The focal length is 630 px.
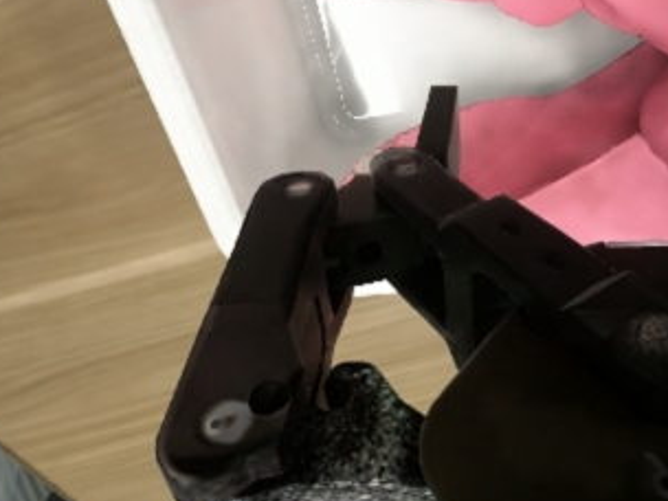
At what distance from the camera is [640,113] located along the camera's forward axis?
232mm

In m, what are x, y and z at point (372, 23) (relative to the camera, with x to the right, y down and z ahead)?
(0.019, -0.105, 0.281)

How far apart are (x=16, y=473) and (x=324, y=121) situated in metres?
1.689

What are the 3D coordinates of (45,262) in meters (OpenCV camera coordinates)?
(-0.160, 0.002, 0.429)

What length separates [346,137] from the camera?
31.8cm

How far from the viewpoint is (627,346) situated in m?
0.069

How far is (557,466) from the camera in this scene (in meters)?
0.068

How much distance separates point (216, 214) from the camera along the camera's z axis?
24.3 centimetres

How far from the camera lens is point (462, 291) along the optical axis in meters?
0.099

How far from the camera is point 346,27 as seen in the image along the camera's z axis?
0.936 feet

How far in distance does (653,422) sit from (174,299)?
0.384m

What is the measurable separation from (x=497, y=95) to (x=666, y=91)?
0.084m

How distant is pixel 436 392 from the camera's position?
0.450 metres

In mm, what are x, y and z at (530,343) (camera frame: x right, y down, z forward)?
(26, 12, 81)

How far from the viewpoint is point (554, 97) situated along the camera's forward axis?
262 mm

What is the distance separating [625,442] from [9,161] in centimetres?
37.6
